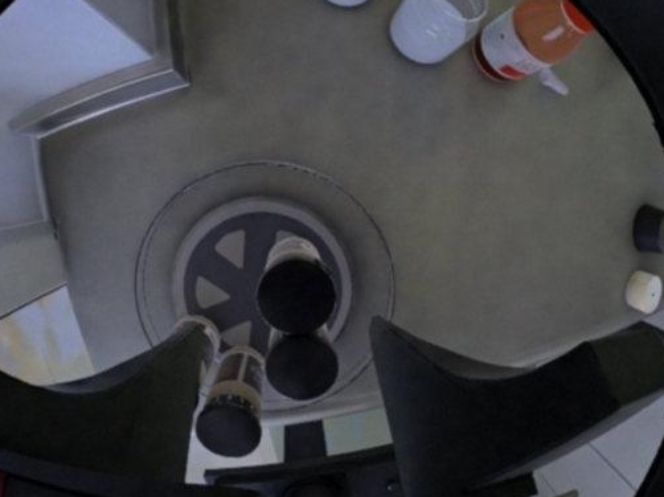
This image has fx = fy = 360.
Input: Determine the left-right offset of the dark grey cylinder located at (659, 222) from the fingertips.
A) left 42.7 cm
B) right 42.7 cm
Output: B) right 42.7 cm
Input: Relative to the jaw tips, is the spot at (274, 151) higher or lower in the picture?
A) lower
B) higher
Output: B) higher
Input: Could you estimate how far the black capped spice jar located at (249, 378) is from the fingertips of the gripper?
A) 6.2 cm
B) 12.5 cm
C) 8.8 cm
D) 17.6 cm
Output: B) 12.5 cm
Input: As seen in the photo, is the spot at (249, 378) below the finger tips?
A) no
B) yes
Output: B) yes
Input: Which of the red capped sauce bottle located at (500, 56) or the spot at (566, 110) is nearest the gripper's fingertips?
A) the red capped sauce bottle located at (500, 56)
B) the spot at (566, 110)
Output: A) the red capped sauce bottle located at (500, 56)
